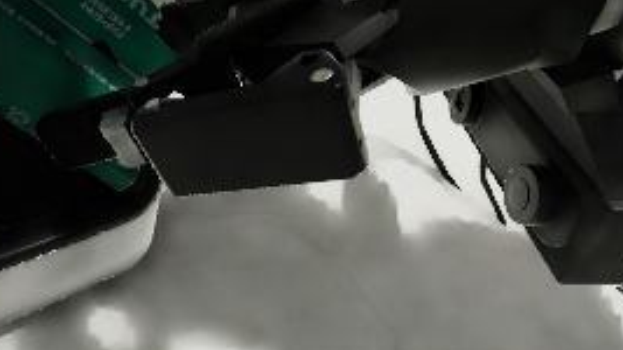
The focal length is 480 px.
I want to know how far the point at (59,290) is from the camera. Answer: 0.175 metres
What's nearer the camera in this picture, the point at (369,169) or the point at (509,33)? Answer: The point at (509,33)
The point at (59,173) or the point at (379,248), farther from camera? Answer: The point at (379,248)
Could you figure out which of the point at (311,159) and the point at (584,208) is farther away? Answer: The point at (584,208)
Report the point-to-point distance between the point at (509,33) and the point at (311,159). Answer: 0.067 metres
